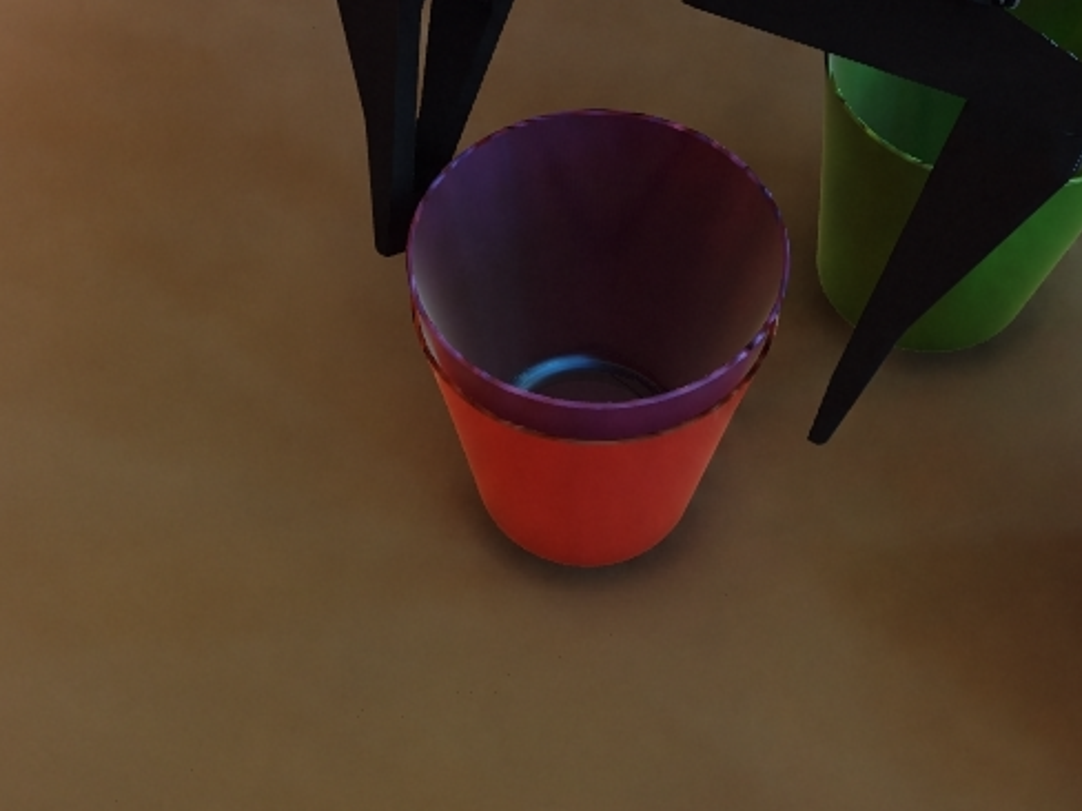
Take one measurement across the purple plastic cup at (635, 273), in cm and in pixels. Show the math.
True size ≈ 7.9 cm
Endpoints: (407, 273), (788, 273)
Size in the image = 788 - 407 = 381 px
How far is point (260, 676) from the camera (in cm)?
34.4
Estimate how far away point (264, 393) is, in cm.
39.0
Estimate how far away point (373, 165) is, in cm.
29.6
